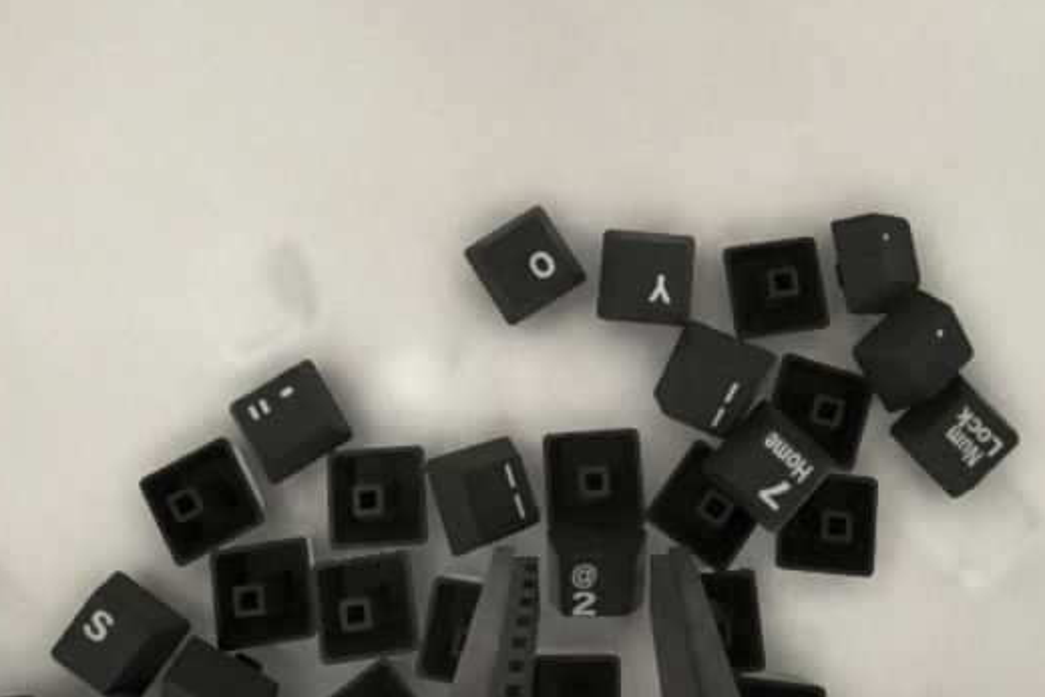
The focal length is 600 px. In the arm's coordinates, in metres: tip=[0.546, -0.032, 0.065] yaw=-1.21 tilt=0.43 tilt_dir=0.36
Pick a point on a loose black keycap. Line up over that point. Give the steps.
Loose black keycap: at (776, 448)
Going straight down, the gripper lands at: (592, 576)
Error right in the image: about 0.032 m
Error up in the image: about 0.023 m
Image right, in the arm's axes = (cos(yaw), sin(yaw)) = (cos(-1.21), sin(-1.21)) = (0.353, -0.936)
Image up, in the arm's axes = (-sin(yaw), cos(yaw)) = (0.936, 0.353)
Move = error right * image right + error up * image up = 0.032 * (0.353, -0.936) + 0.023 * (0.936, 0.353) = (0.033, -0.022) m
New position = tip + move = (0.546, -0.032) + (0.033, -0.022) = (0.579, -0.054) m
Length of the move = sqrt(0.033^2 + (-0.022)^2) = 0.040 m
Already lined up (within 0.02 m)? 0.040 >= 0.02, so no
